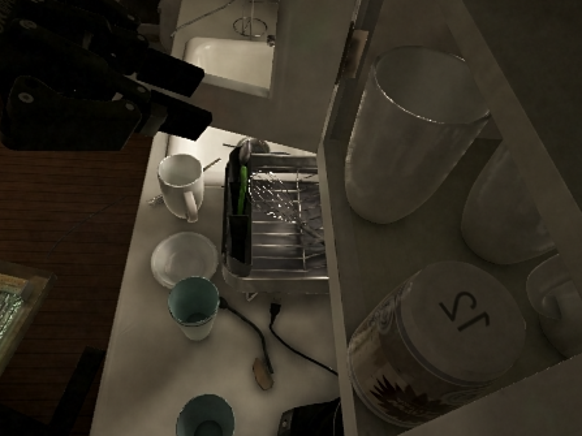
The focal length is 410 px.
### Please estimate how far the brown block at pixel (266, 383) lies from point (142, 238).
Options: 42 cm | 29 cm
42 cm

### Please estimate how far the cylindrical container at pixel (413, 380) lies from the drinking vessel at pixel (430, 112).
Options: 24 cm | 16 cm
24 cm

### Please estimate how far the white bowl at pixel (176, 251) lies from the pale teal cup at pixel (202, 293).
Options: 24 cm | 17 cm
17 cm

### Please estimate how far point (274, 107) lies from point (395, 359).
Options: 72 cm | 16 cm | 26 cm | 43 cm
26 cm

